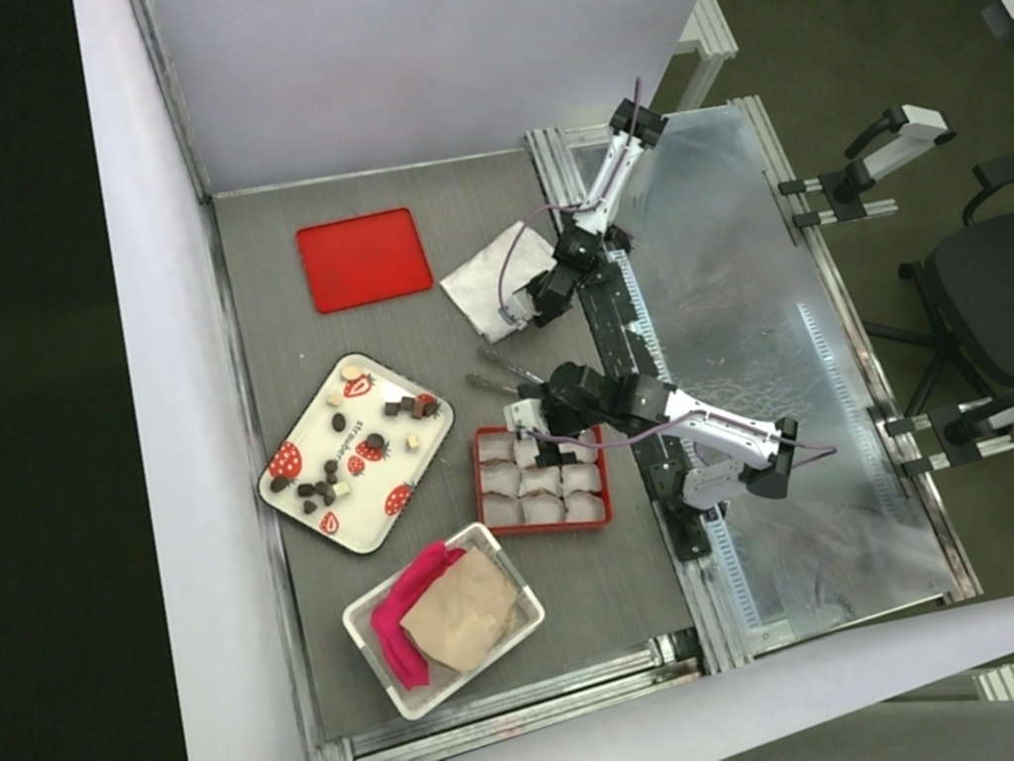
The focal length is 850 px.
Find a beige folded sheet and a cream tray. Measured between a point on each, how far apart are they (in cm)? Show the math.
Beige folded sheet: at (472, 588), depth ~ 150.1 cm
Cream tray: at (381, 508), depth ~ 161.2 cm
Difference in the image plane ~ 21.5 cm
Depth difference = 161.2 - 150.1 = 11.1 cm
Straight-line distance = sqrt(difference in the image plane**2 + depth difference**2) = sqrt(21.5**2 + 11.1**2) = 24.2 cm
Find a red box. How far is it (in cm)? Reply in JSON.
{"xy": [597, 462], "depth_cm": 170.4}
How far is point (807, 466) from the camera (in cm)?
177.0
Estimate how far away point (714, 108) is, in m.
2.079
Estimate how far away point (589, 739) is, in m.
1.111
